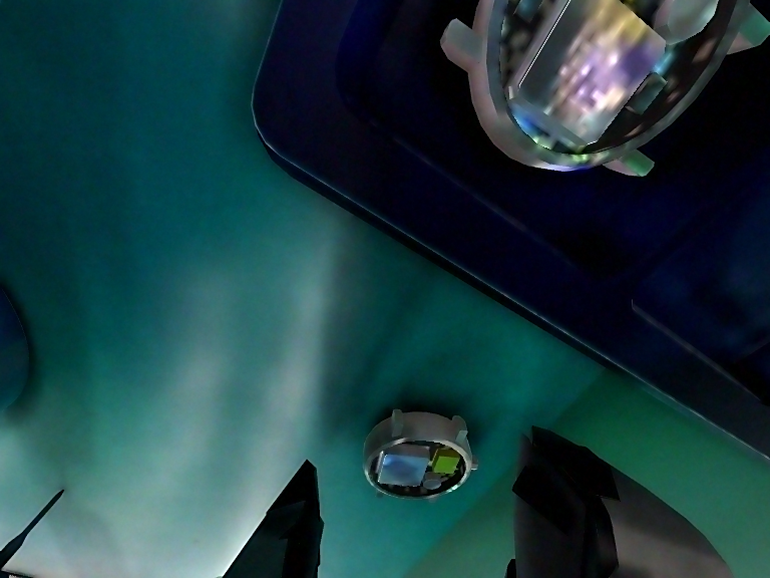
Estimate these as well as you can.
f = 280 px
alignment move for the point at 151,554?
[a] 13.0 cm to the left, then 7.6 cm down
[b] 13.0 cm to the left, then 7.6 cm up
[c] 13.0 cm to the right, then 7.6 cm up
[d] 13.0 cm to the right, then 7.6 cm down
a
how far is the hand from the point at 107,464 at the finger tips
[a] 7.4 cm
[b] 11.7 cm
b
Say whether the arm needs to shift left or right to align with the point at 70,468.
[a] left
[b] right
a
Suppose you drive the end effector forward by 2 cm. Would you still come up short of the point at 151,554?
[a] No
[b] Yes
b
